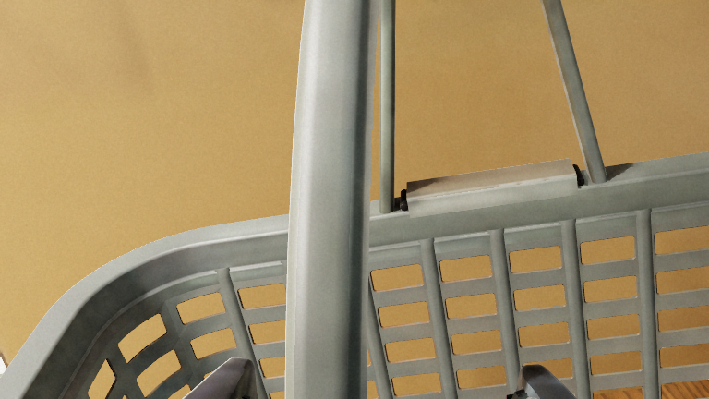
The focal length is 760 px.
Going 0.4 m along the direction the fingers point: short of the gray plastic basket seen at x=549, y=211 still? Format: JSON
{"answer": false}
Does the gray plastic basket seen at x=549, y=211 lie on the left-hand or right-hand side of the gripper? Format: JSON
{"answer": "right"}
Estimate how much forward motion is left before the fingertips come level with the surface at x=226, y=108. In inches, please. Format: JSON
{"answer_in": 16.2}
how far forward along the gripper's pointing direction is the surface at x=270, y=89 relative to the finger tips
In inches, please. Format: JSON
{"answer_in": 16.3}
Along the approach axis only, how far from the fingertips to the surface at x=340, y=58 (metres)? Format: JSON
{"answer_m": 0.006}
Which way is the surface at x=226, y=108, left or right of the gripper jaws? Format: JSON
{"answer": "left"}
